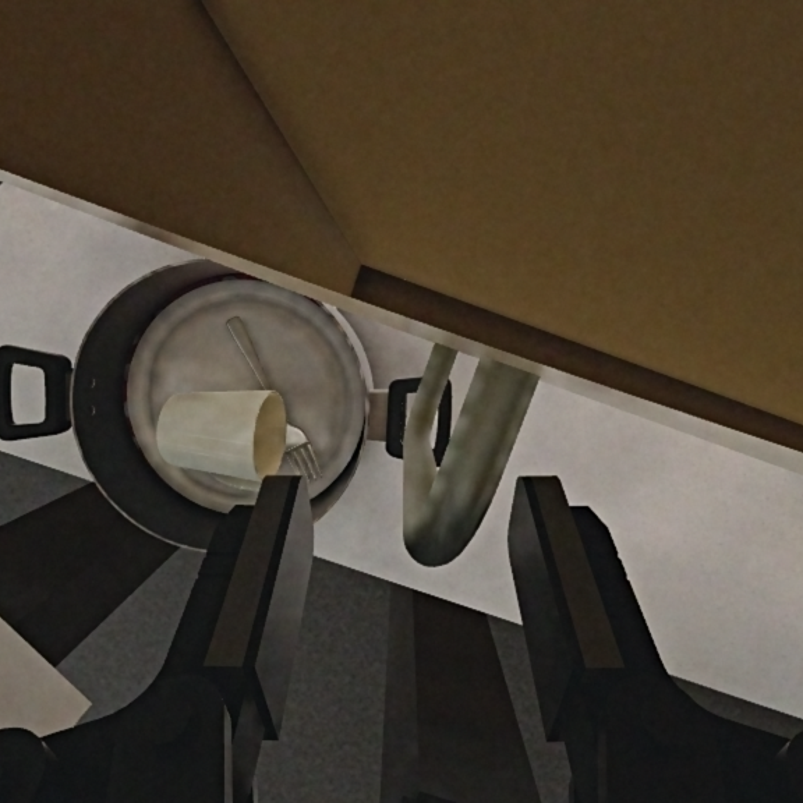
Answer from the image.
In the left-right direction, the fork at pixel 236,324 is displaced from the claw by 6.2 in left.
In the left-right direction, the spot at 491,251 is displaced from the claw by 0.6 in right.
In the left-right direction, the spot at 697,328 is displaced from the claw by 2.1 in right.
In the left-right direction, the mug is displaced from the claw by 5.3 in left.
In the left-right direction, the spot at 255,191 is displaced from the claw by 0.8 in left.
